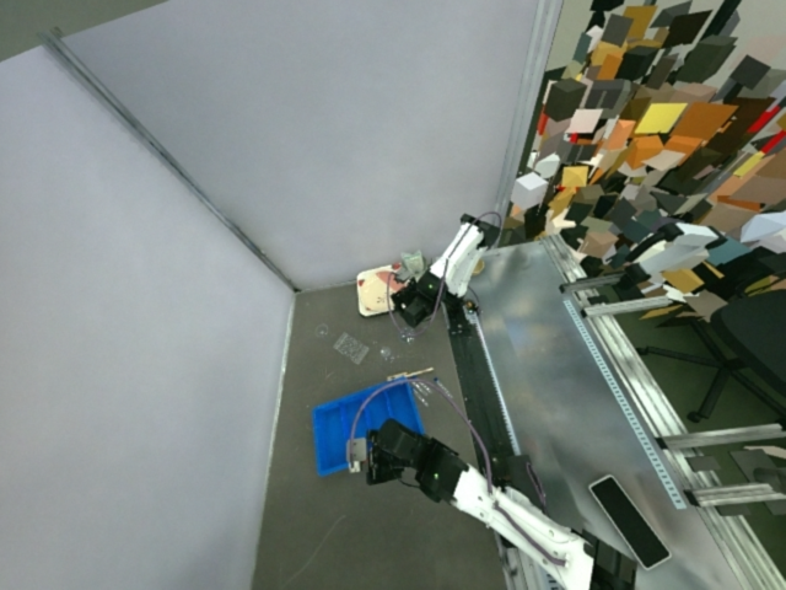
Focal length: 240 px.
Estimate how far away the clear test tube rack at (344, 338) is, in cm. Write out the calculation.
Real size ≈ 13.2 cm
Edges: (338, 339), (363, 356)
Size in pixels = √((363 - 338)² + (356 - 339)²) = 30 px
Distance from the camera = focal length · real size / size in pixels = 240 · 13.2 / 30 = 105.6 cm
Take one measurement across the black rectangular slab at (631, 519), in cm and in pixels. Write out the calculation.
Real size ≈ 7.9 cm
Edges: (616, 530), (640, 513)
Size in pixels = √((640 - 616)² + (530 - 513)²) = 29 px
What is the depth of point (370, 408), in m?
0.878
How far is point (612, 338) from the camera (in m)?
0.860
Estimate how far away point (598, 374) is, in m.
0.808
